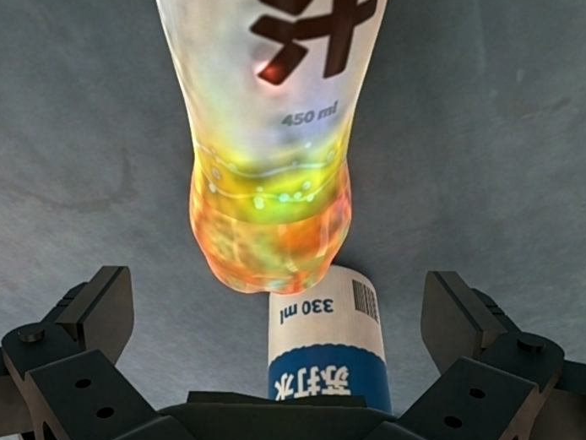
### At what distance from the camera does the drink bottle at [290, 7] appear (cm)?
Looks like 12.0 centimeters.

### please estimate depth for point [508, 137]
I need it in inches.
Roughly 9.2 inches from the viewpoint.

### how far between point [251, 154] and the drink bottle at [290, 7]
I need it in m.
Straight line: 0.050 meters.

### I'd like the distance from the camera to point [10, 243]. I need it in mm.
Looks like 281 millimeters.

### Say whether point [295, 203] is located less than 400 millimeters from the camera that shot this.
yes

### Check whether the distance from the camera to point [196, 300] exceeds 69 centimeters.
no

